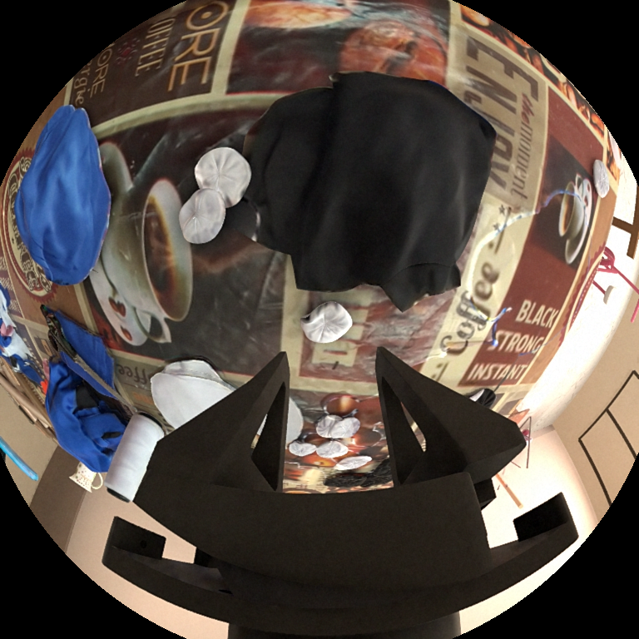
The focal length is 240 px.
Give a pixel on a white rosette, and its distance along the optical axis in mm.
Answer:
(336, 318), 136 mm

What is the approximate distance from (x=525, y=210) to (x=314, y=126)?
5.48 inches

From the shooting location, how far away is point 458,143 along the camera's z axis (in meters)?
0.074

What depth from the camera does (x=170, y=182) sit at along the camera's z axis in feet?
0.324

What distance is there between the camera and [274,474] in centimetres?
8.0

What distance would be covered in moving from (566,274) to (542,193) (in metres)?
0.083

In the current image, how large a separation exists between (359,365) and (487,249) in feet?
0.392

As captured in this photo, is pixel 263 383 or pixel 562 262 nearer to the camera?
pixel 263 383

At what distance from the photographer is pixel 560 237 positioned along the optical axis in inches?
4.27

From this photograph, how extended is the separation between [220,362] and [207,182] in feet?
0.405

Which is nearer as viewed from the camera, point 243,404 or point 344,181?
point 243,404

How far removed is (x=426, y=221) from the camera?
0.289ft

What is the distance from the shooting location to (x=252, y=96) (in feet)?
0.254

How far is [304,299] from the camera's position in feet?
0.456

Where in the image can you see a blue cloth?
(81, 210)

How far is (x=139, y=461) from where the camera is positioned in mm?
167

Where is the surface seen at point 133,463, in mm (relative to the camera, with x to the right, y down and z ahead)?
(-190, 148, 159)

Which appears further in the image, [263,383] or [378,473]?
[378,473]

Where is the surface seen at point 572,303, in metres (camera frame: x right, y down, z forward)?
(0.247, -0.016, 0.138)
